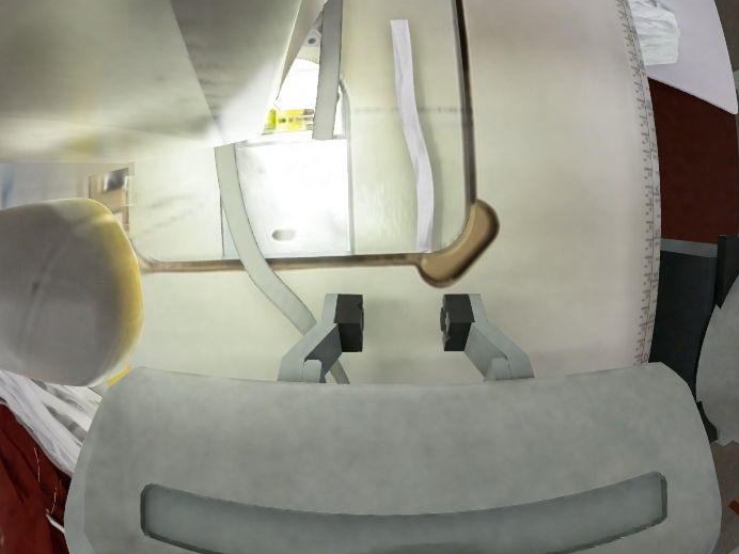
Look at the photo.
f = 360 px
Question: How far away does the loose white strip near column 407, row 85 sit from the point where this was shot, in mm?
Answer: 150

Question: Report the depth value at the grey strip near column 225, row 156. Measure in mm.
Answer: 161

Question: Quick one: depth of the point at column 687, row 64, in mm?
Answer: 370

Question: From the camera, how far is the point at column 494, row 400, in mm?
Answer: 92

